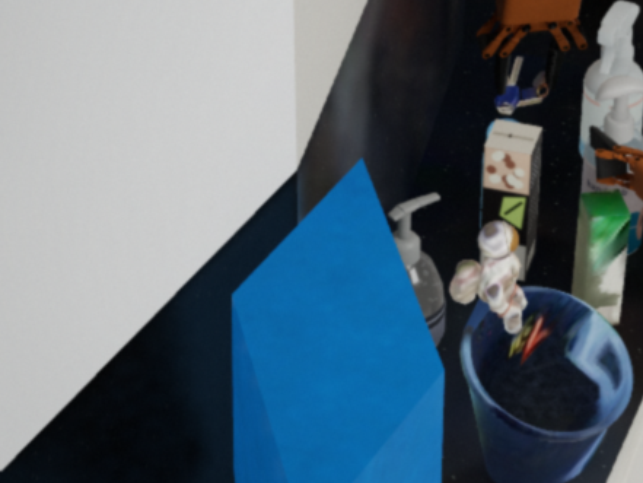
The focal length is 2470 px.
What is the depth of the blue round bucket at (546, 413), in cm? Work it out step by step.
Physical size ≈ 17.9 cm
Edges: (527, 286), (573, 477)
Apparent size = √((573 - 527)² + (477 - 286)²) = 196 px
Depth = focal length · physical size / apparent size = 2470 · 17.9 / 196 = 225.6 cm
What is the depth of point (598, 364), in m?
2.310
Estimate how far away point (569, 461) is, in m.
2.234
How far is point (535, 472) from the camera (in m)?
2.224
